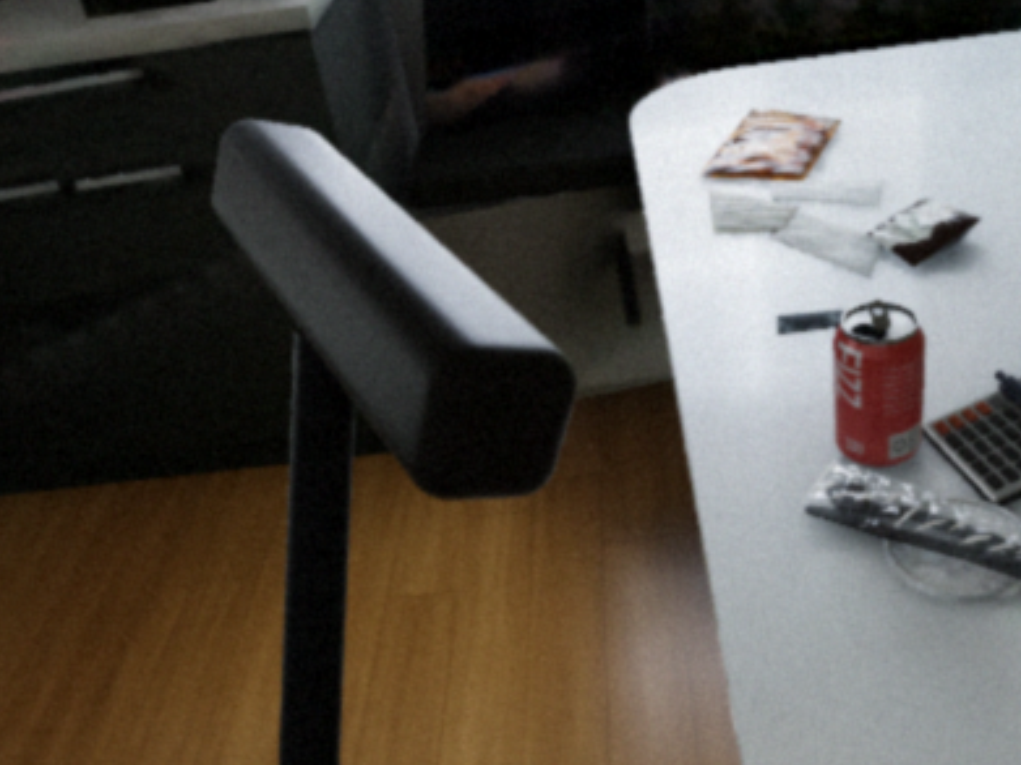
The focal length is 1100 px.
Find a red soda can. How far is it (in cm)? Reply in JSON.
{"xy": [886, 437], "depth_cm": 83.6}
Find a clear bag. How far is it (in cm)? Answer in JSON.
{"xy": [985, 539], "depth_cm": 76.3}
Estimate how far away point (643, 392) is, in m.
2.31
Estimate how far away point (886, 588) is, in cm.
75.8
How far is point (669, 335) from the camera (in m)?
1.07
